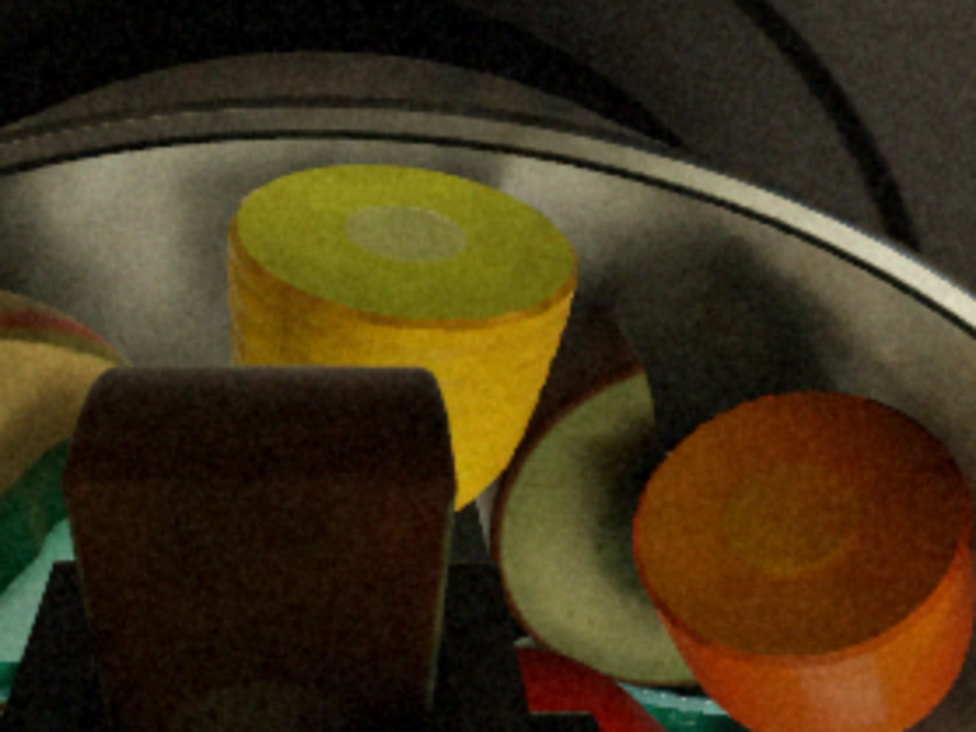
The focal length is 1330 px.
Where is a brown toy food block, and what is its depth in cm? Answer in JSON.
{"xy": [222, 726], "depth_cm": 8.9}
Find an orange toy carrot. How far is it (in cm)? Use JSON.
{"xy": [809, 576], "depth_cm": 14.4}
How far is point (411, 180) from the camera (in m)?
0.17
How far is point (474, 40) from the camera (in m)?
0.17
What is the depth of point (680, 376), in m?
0.19
